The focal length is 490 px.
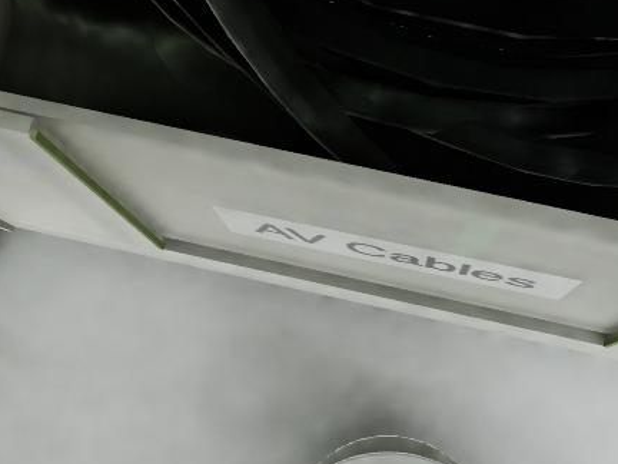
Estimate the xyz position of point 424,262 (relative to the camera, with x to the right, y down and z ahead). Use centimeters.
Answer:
(2.1, 0.6, 8.3)

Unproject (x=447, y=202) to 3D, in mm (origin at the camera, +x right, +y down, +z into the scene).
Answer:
(19, -3, 62)

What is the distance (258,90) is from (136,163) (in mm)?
32

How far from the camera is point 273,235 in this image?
0.301ft

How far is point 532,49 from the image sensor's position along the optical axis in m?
0.081

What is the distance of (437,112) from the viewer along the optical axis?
8.0cm

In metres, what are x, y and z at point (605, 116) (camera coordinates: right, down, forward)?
(0.051, -0.019, 0.077)

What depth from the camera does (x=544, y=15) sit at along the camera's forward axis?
5.2cm

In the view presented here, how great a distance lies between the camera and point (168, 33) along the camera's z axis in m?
0.104

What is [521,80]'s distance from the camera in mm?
64

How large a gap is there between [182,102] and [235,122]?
12mm

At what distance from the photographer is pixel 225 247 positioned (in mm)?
109

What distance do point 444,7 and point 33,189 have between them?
78mm

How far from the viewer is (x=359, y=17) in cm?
6.7

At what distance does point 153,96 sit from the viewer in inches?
4.12
